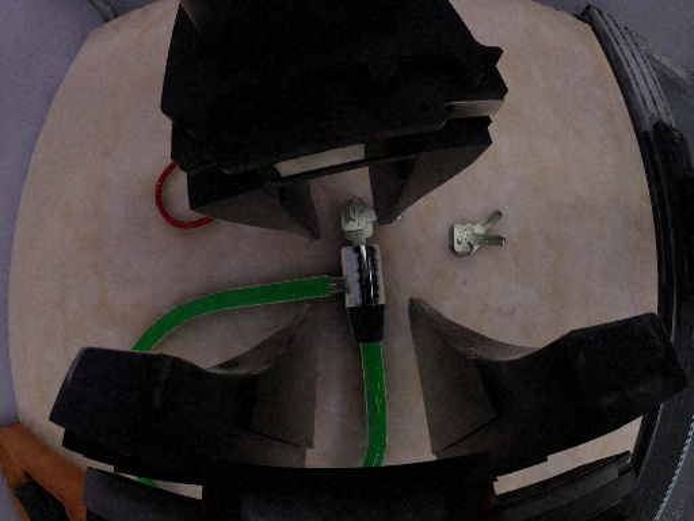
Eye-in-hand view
The depth of the small red padlock at (205, 219) is 19.0cm.
The keys at (475, 236) and the surface at (88, 333) sit about 32.0cm from each other.
The real-world distance between the green cable lock at (355, 266) and the small red padlock at (205, 219) is approximately 11.0cm.
From the look of it, the surface at (309, 316) is 12.3cm from the camera.
